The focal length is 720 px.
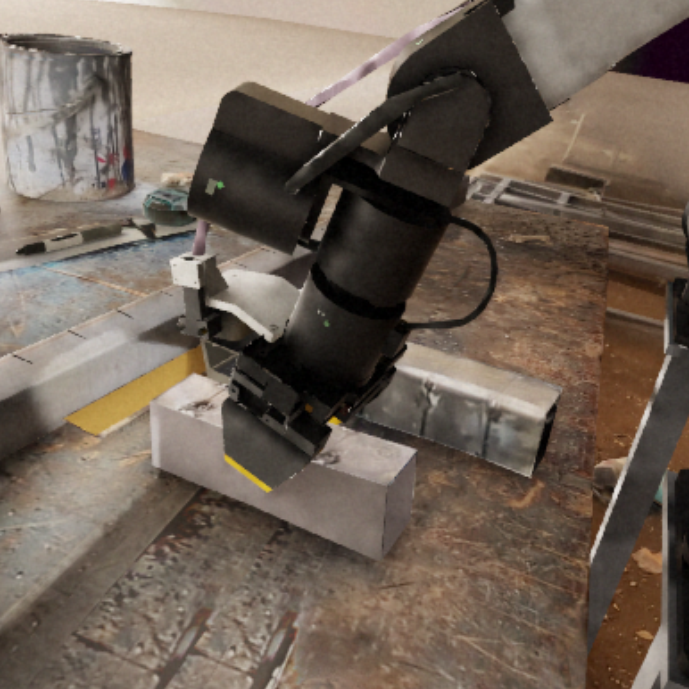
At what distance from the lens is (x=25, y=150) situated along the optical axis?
946mm

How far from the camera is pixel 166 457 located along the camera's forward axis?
494 mm

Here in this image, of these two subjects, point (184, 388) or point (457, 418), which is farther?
point (457, 418)

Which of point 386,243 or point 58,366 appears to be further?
point 58,366

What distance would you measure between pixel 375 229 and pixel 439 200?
0.036 meters

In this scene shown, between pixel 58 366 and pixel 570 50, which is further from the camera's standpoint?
pixel 58 366

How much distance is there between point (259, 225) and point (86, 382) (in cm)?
25.2

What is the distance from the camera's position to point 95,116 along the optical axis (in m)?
0.947

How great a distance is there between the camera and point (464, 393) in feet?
1.768

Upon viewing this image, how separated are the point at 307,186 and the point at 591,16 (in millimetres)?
141

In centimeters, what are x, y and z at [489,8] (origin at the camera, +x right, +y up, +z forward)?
(5.9, 13.8, 29.8)

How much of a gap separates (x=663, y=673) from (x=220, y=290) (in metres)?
0.332

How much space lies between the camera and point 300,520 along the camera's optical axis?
45.8 centimetres

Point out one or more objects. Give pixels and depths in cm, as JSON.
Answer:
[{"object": "marker pen", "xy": [66, 240], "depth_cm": 82.2}, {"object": "green tape measure", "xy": [165, 211], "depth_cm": 91.3}, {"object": "paint can", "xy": [77, 107], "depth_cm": 92.9}]

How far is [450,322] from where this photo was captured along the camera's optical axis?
1.269 ft

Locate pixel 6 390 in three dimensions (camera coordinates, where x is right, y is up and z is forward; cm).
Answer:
(-22.9, -3.1, 48.0)

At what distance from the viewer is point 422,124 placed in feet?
1.010

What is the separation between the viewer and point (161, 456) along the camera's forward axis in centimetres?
49.5
